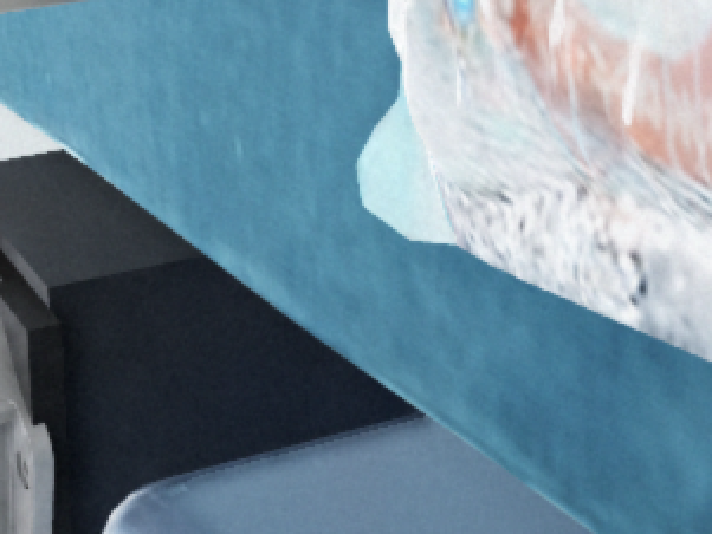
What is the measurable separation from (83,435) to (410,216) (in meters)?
0.414

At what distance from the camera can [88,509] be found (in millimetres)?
807

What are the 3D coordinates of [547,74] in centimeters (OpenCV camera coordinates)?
(3.4, -3.4, 31.9)

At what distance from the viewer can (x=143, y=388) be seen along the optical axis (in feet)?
2.607

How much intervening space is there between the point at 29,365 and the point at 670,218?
471 millimetres

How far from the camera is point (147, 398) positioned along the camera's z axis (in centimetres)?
79.8

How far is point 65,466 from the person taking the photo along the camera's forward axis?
772 millimetres

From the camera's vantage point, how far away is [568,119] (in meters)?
0.319

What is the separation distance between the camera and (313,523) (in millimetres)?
658

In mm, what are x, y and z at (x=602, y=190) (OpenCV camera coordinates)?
(44, -14, 326)

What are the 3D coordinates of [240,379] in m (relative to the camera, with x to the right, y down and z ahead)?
(-0.053, 0.052, 0.819)

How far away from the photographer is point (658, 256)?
318 mm

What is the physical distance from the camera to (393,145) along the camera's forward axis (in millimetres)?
411

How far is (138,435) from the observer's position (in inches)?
31.66

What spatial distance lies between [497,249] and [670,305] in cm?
5.7
